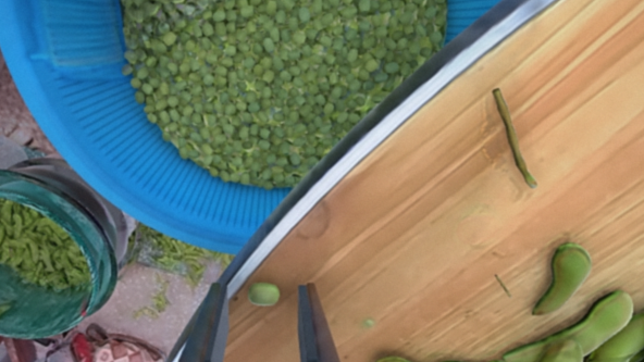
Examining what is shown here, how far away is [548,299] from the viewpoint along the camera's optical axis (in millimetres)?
176

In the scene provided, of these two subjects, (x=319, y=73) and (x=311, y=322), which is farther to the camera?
(x=319, y=73)

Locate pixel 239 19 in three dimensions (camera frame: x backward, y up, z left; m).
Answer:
(-0.375, 0.167, 0.089)

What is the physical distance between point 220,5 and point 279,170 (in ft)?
0.601

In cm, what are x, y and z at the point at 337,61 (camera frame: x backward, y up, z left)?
(-39.4, 12.5, -1.1)

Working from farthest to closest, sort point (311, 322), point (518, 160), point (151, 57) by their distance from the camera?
point (151, 57) > point (518, 160) > point (311, 322)

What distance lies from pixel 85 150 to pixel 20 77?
0.075m

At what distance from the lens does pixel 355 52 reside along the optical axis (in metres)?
0.385

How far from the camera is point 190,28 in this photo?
0.373 m

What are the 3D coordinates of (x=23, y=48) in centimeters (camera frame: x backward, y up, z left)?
(-26.7, 10.6, 24.0)

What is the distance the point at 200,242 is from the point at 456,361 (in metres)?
0.251

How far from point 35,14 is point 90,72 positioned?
0.068m

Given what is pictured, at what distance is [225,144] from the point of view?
415 mm

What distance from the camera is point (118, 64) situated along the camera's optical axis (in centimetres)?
37.1

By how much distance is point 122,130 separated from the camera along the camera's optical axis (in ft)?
1.172

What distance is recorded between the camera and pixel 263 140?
0.408m

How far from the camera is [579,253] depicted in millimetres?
165

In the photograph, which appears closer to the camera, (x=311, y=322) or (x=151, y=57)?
(x=311, y=322)

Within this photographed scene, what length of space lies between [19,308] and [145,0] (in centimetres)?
66.8

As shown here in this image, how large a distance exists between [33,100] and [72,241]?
495 millimetres

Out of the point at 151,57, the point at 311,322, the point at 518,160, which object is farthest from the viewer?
the point at 151,57

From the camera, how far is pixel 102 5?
34.6 centimetres
